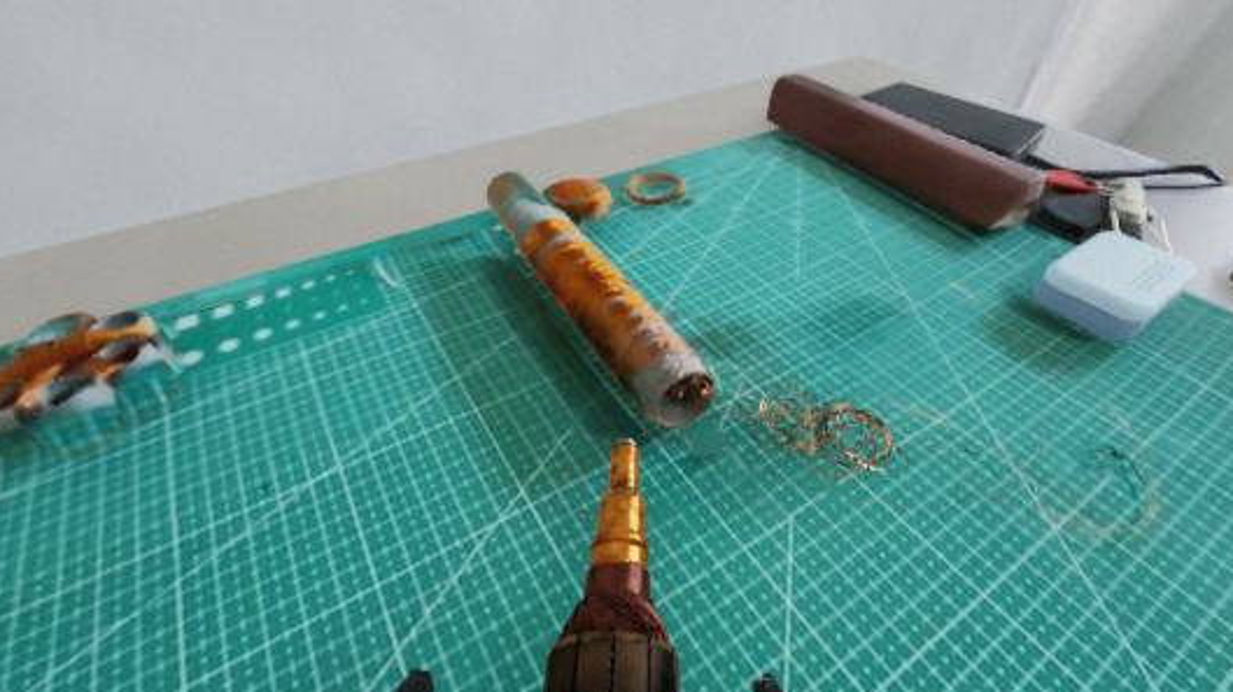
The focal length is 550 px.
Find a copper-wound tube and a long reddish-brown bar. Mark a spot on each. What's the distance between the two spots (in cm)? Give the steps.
Copper-wound tube: pixel (644, 362), depth ≈ 19.4 cm
Long reddish-brown bar: pixel (863, 140), depth ≈ 35.0 cm
Gap across the image ≈ 19.9 cm
Depth gap = 35.0 - 19.4 = 15.6 cm
Total distance = √(gap across the image² + depth gap²) = √(19.9² + 15.6²) = 25.3 cm
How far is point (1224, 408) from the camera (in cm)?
21.5
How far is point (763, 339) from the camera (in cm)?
24.4
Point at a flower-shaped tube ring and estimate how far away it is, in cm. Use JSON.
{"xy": [71, 408], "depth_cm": 18.9}
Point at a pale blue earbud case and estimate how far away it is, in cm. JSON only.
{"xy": [1136, 276], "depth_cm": 24.5}
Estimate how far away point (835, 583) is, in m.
0.17
